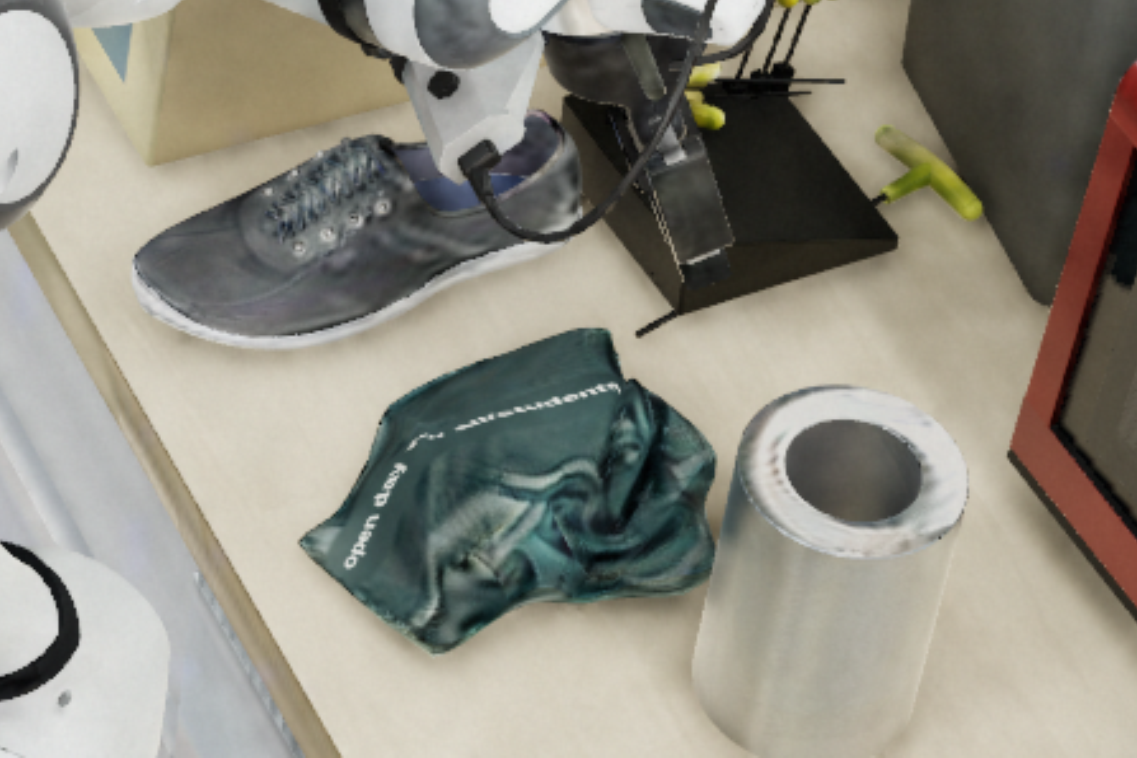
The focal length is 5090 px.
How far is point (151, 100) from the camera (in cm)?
255.8
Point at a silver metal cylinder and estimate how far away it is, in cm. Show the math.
Position in the image: (855, 604)
Opposite edges: (717, 548), (940, 604)
Span in the image = √((940 - 717)² + (604 - 548)²) = 230 px
Physical span ≈ 10.5 cm
Distance from the camera = focal length · physical span / span in the image = 5090 · 10.5 / 230 = 232.4 cm
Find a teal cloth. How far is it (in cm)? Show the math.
Position in the image: (464, 512)
Opposite edges: (300, 544), (709, 441)
Span in the image = √((709 - 300)² + (544 - 441)²) = 422 px
Physical span ≈ 20.3 cm
Distance from the camera = focal length · physical span / span in the image = 5090 · 20.3 / 422 = 244.9 cm
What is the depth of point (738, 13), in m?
2.182
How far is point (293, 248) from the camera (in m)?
2.490
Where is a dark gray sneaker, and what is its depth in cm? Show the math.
Position in the image: (337, 258)
Opposite edges: (309, 160), (377, 325)
Span in the image = √((377 - 309)² + (325 - 160)²) = 178 px
Physical span ≈ 8.8 cm
Distance from the camera = focal length · physical span / span in the image = 5090 · 8.8 / 178 = 251.6 cm
